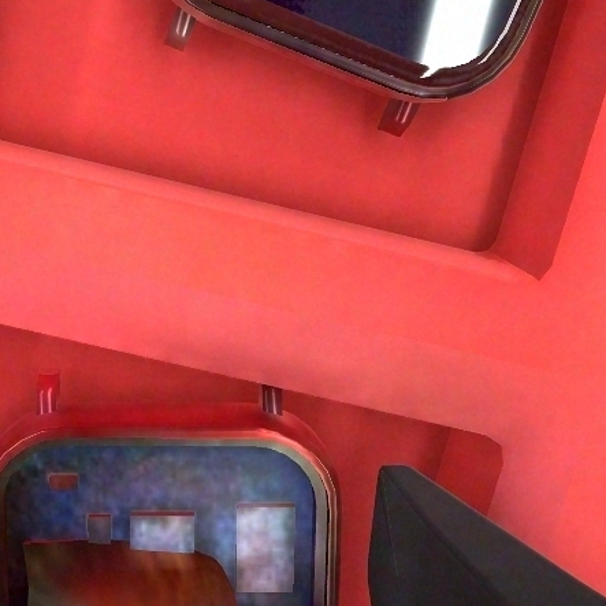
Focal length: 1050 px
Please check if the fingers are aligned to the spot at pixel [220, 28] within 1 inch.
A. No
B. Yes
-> A
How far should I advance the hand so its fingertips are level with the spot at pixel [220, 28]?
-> 1.2 centimetres
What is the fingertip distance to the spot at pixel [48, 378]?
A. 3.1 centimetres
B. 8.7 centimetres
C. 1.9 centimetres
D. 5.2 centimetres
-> C
